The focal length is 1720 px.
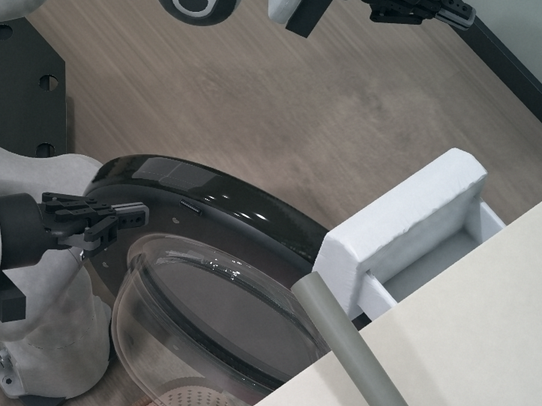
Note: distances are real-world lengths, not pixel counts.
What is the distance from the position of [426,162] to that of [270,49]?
30.2 centimetres

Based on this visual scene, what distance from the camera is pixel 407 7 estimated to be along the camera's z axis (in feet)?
5.86

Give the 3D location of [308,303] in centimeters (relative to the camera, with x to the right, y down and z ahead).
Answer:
(2.9, 7.8, 133.6)

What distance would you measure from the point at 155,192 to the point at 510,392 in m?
0.53

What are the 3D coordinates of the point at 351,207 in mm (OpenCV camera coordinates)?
(118, 7, 2516)

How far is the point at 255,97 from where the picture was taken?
2.60m

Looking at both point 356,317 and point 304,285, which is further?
point 356,317

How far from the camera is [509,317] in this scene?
1430 mm

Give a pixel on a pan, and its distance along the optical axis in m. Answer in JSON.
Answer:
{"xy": [354, 362], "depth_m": 1.319}

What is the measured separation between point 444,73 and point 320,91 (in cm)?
19.4

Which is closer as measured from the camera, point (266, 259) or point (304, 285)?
point (304, 285)

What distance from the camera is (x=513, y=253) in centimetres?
145.7

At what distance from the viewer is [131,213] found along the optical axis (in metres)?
1.79

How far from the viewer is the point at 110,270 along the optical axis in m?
2.02

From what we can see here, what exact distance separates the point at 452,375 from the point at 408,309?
67mm

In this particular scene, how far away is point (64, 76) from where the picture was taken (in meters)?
2.45

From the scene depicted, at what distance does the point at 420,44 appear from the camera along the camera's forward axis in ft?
8.70

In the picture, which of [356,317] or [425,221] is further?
[356,317]
